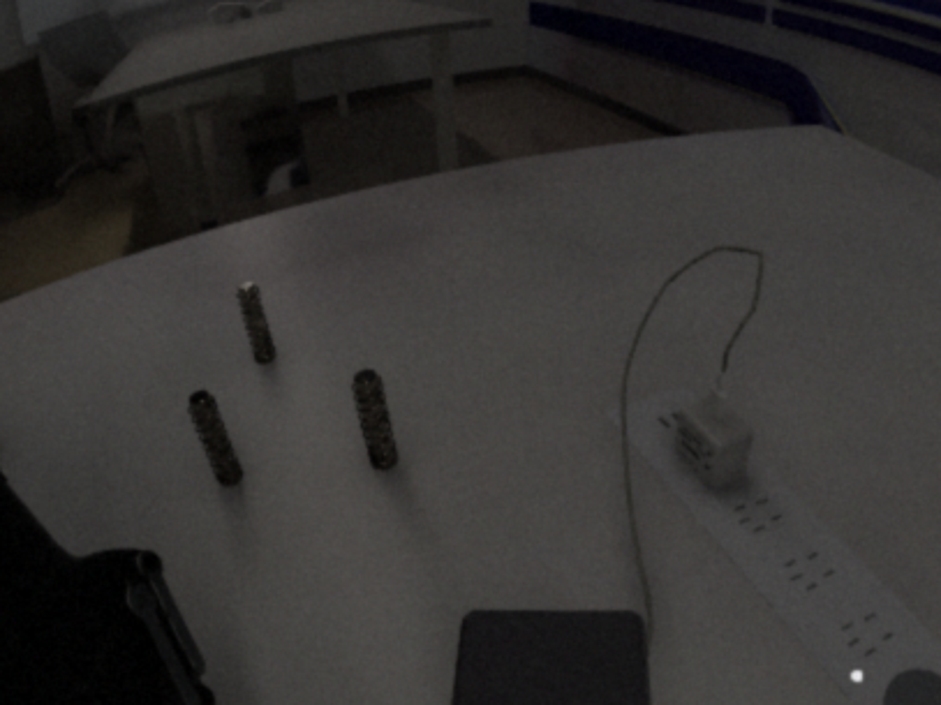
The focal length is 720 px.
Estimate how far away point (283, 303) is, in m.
0.522
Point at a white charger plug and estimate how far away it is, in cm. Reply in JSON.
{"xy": [710, 444], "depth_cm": 34.7}
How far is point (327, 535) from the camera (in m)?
0.343
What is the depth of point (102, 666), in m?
0.167
